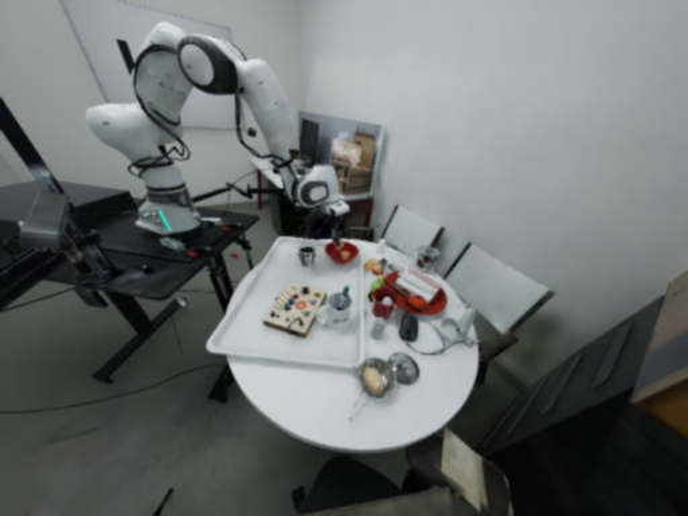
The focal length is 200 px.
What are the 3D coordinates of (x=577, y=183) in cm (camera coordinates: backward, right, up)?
(-87.6, 100.0, 32.0)

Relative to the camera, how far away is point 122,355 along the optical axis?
118.0 centimetres

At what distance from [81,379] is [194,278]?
0.86m

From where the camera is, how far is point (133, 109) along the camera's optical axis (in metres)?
0.58

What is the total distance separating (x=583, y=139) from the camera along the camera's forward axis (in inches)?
32.79

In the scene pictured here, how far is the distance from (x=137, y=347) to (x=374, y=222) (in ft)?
6.56

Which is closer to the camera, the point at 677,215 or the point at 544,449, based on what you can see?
the point at 544,449

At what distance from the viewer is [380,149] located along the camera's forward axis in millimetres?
1680

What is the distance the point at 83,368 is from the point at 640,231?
273.3 cm

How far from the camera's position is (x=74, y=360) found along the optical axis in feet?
3.92

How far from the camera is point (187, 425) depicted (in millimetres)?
1007

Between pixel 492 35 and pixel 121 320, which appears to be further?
pixel 121 320

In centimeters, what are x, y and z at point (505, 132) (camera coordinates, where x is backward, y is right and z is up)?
(-103.7, 82.2, 63.8)

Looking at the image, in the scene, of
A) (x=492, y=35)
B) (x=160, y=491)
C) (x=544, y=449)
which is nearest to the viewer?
(x=544, y=449)

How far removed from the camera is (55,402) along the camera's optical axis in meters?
1.03

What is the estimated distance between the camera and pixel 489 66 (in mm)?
1029

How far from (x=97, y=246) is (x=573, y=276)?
1.81 m
